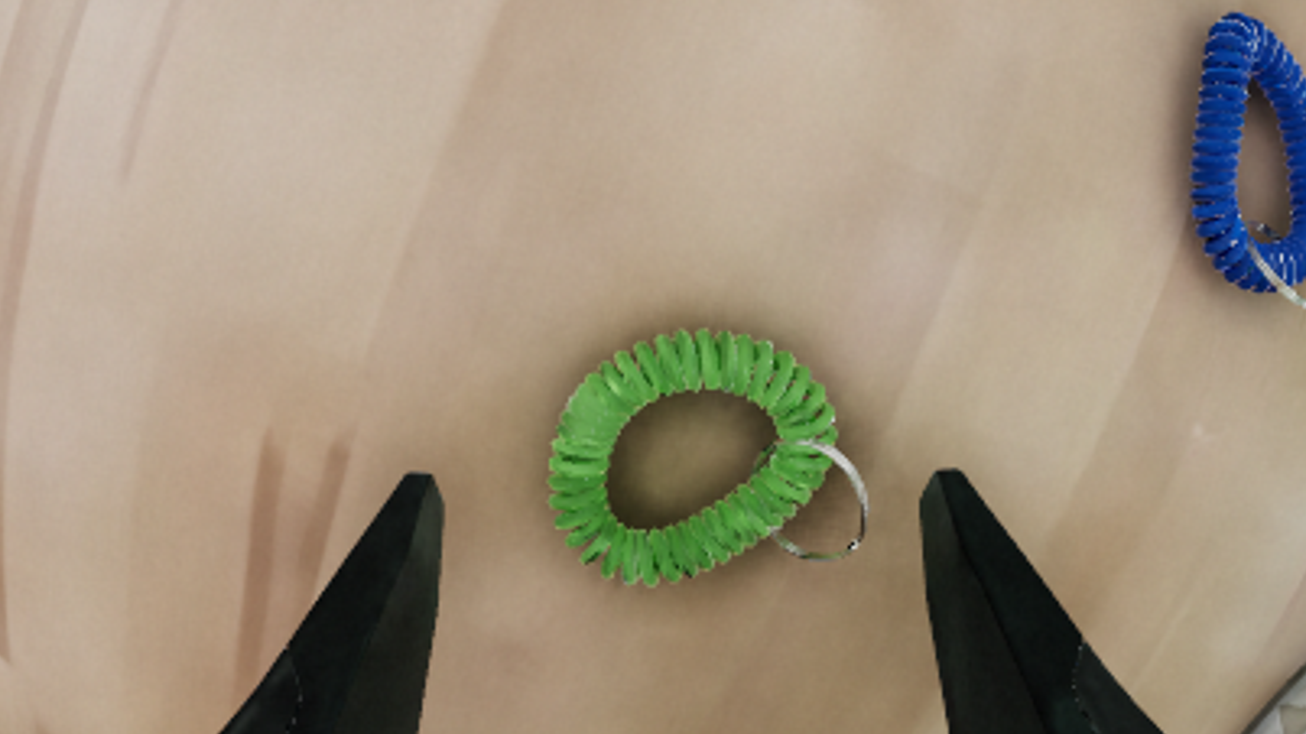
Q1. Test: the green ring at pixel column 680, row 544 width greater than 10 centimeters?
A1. no

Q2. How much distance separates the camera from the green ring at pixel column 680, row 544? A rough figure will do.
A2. 13 centimeters

